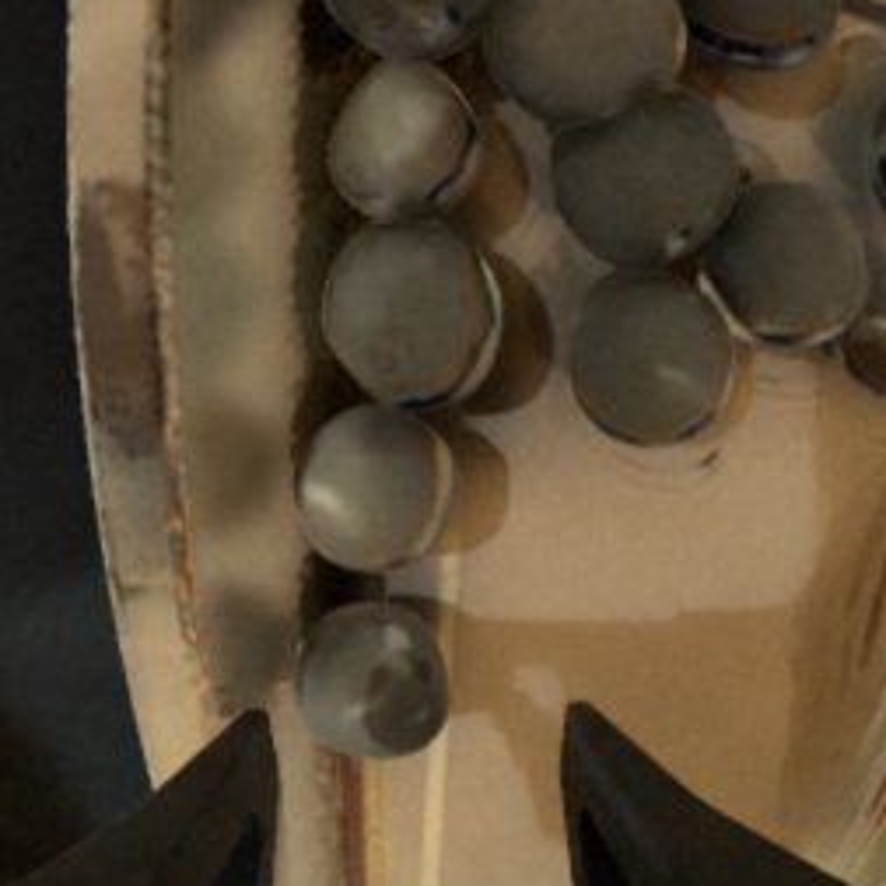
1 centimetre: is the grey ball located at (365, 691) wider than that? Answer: yes
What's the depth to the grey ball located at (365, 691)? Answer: 0.13 metres
